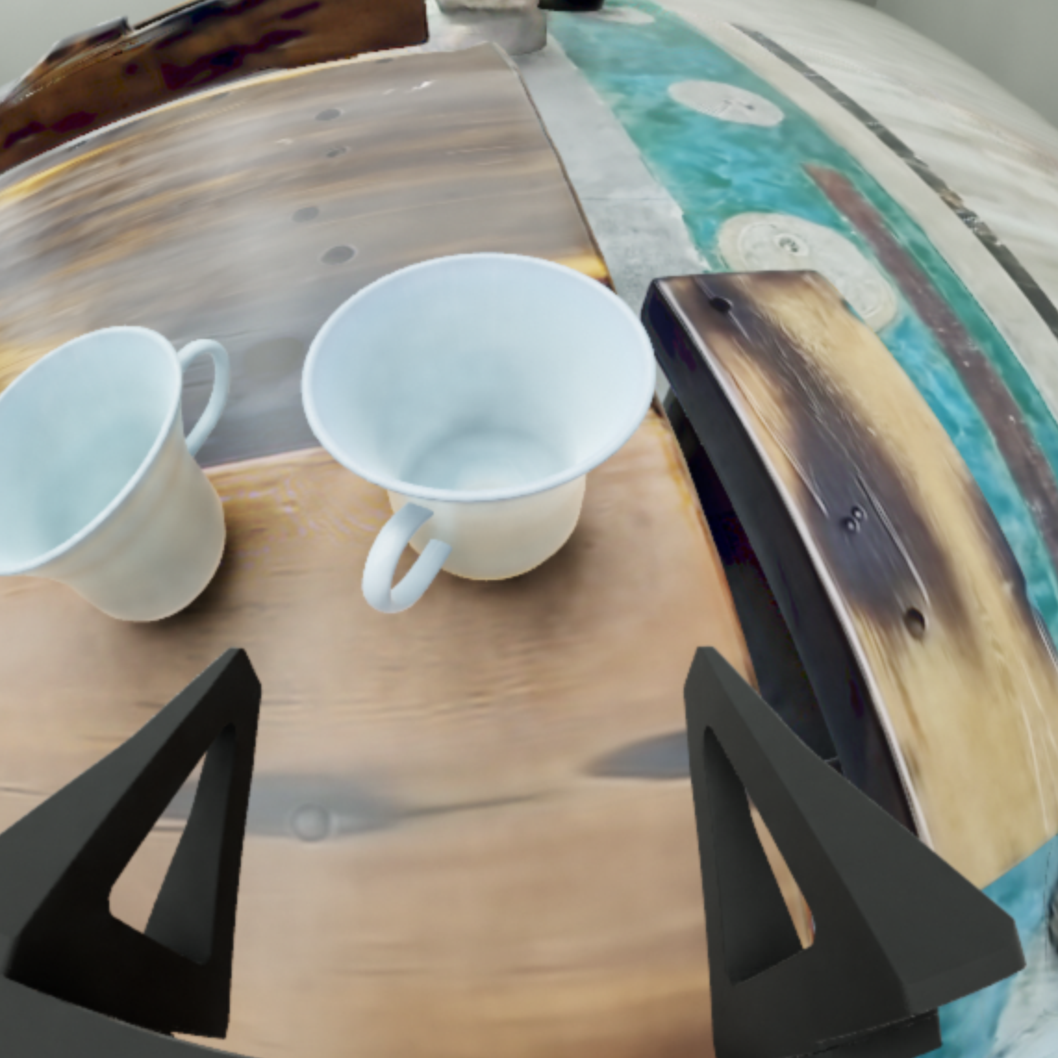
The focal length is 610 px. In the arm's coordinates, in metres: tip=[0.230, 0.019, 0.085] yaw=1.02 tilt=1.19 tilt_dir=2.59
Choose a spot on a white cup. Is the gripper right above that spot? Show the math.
White cup: pixel (495, 478)
Where the gripper would land: (480, 733)
Error right in the picture ≈ 0.004 m
Error up in the picture ≈ 0.087 m
Picture right, in the arm's axes = (cos(yaw), sin(yaw)) = (cos(1.02), sin(1.02)) = (0.523, 0.852)
Picture up, in the arm's axes = (-sin(yaw), cos(yaw)) = (-0.852, 0.523)
Move = error right * picture right + error up * picture up = 0.004 * (0.523, 0.852) + 0.087 * (-0.852, 0.523) = (-0.072, 0.049) m
Goal = tip + move = (0.230, 0.019) + (-0.072, 0.049) = (0.158, 0.068) m
Length of the move = sqrt((-0.072)^2 + 0.049^2) = 0.087 m
Lined up (within 0.02 m)? 0.087 >= 0.02, so no
